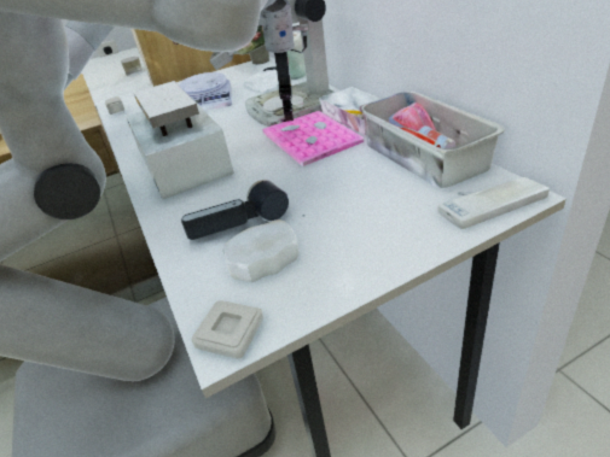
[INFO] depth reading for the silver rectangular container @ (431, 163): 28.7 inches
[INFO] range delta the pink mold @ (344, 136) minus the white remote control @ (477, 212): 10.4 inches
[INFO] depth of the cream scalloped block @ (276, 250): 24.4 inches
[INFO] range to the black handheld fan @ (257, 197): 27.8 inches
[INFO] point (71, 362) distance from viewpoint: 36.6 inches
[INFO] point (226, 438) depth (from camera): 41.2 inches
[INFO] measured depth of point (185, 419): 39.8 inches
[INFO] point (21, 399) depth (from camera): 43.6 inches
